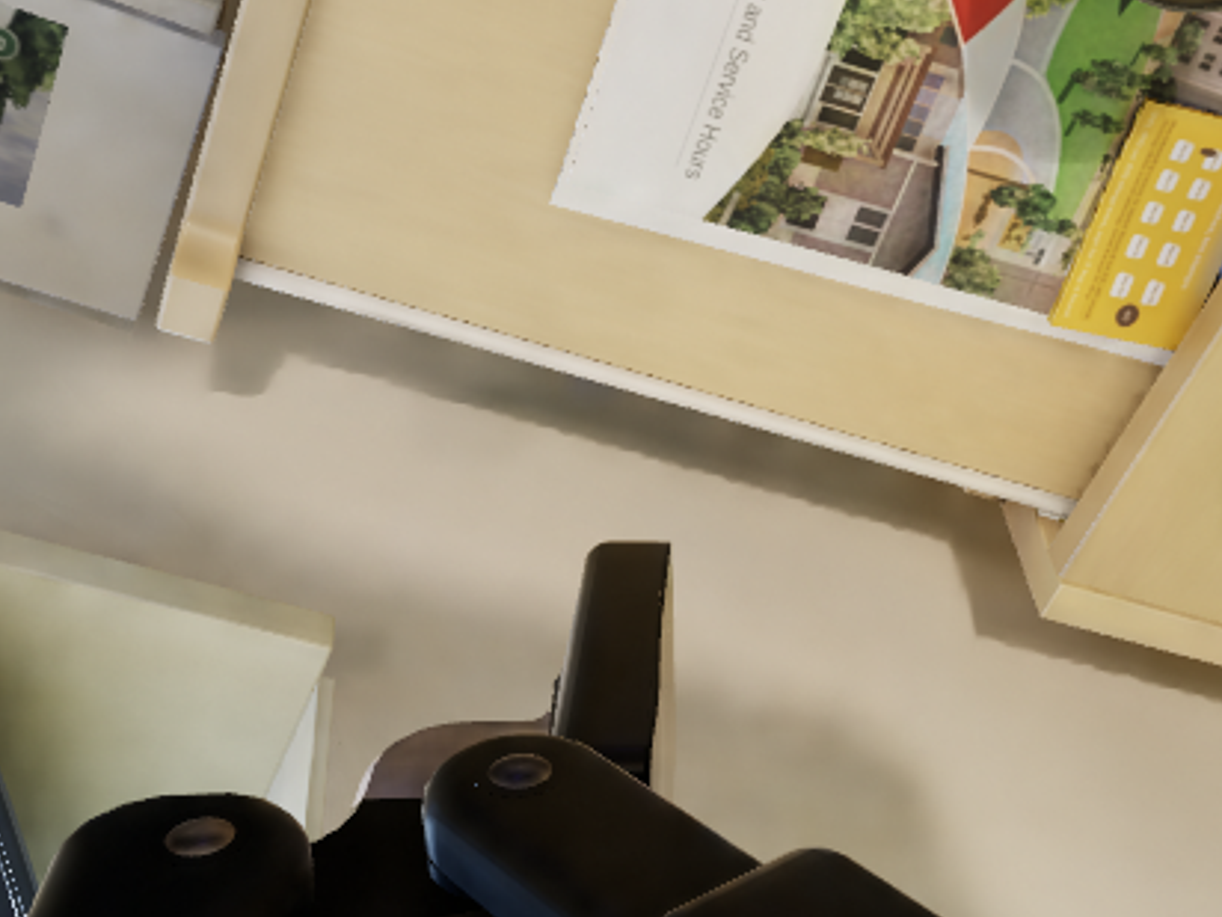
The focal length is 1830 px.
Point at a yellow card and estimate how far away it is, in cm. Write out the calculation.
Position in the image: (1220, 164)
Edge pixels: (1118, 337), (1216, 115)
Size in the image = sqrt((1216 - 1118)**2 + (337 - 115)**2) = 243 px
True size ~ 8.7 cm
Depth = focal length * true size / size in the image = 1830 * 8.7 / 243 = 65.5 cm
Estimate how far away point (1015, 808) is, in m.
0.759
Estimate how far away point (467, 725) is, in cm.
12.8
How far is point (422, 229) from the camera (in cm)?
60.9
